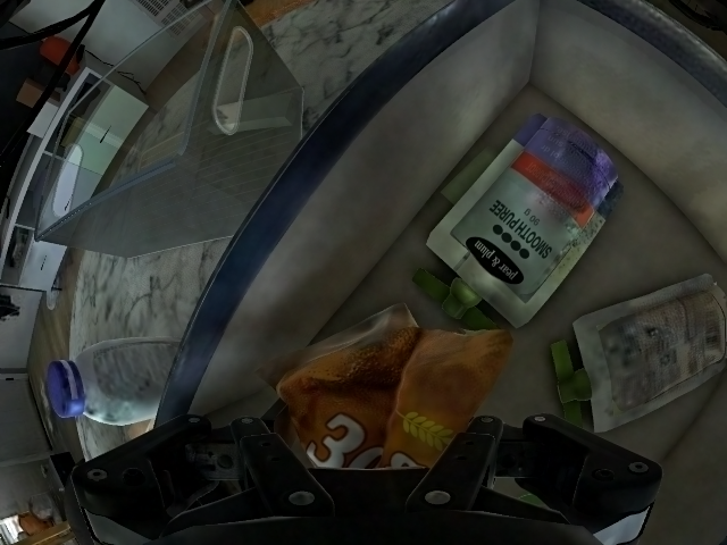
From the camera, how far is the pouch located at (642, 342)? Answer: Roughly 13.5 centimeters
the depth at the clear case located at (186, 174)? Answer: Roughly 13.7 centimeters
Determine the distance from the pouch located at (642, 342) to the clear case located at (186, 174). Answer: Roughly 27.1 centimeters
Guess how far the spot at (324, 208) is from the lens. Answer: Roughly 13.4 centimeters
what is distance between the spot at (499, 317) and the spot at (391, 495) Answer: Roughly 14.8 centimeters
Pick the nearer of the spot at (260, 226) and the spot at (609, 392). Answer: The spot at (260, 226)
